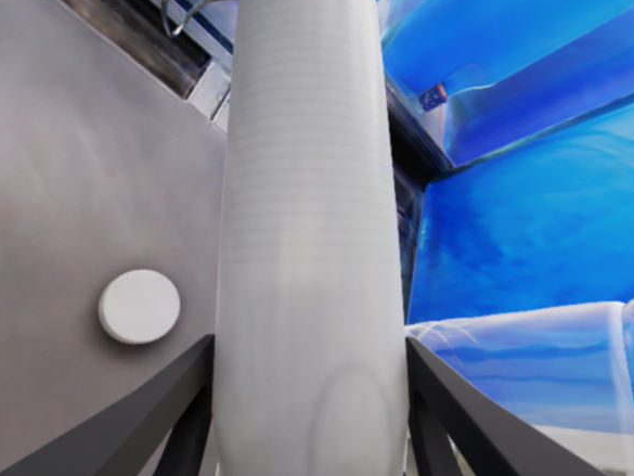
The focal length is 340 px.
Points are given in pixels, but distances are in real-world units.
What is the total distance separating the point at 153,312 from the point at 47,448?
0.17 meters

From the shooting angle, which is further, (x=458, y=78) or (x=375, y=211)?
(x=458, y=78)

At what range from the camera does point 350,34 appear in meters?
0.10

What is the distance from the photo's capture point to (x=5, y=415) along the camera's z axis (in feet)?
0.54

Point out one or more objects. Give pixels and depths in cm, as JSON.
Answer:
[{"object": "white bottle cap", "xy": [152, 305], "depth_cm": 21.5}]

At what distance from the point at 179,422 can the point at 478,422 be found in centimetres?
7.3

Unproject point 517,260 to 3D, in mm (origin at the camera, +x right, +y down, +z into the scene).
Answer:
(198, 23, 346)

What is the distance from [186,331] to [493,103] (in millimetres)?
639

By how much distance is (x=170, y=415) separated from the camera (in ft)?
0.24

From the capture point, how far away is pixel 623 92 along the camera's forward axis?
0.52m

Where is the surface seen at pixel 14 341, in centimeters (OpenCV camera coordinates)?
(-15.8, 5.4, 17.4)

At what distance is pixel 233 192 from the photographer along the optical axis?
0.10 meters

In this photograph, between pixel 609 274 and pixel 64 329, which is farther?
pixel 609 274

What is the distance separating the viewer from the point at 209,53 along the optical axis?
330 mm

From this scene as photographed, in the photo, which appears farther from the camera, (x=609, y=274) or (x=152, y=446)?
(x=609, y=274)

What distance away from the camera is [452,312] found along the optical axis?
0.36 m

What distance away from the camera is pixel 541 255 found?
33.2 centimetres

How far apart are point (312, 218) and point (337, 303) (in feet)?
0.07
